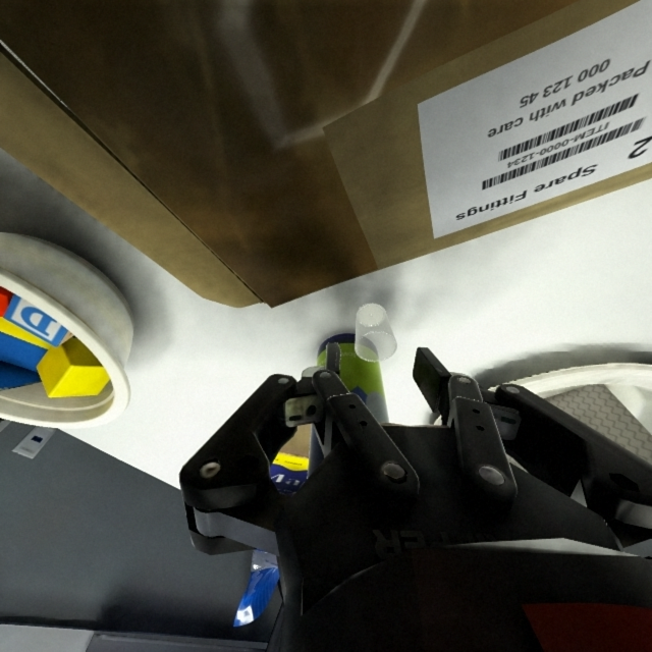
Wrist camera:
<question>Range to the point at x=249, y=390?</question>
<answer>26.4 centimetres</answer>
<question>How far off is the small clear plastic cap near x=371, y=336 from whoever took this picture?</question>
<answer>19.7 centimetres</answer>
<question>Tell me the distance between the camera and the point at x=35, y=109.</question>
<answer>6.6 centimetres</answer>
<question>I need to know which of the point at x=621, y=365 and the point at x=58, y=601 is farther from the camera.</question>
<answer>the point at x=58, y=601</answer>
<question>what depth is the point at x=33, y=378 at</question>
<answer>18.9 centimetres</answer>
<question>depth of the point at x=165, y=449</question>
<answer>35.3 centimetres</answer>
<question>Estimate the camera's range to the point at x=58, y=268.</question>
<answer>15.1 centimetres</answer>
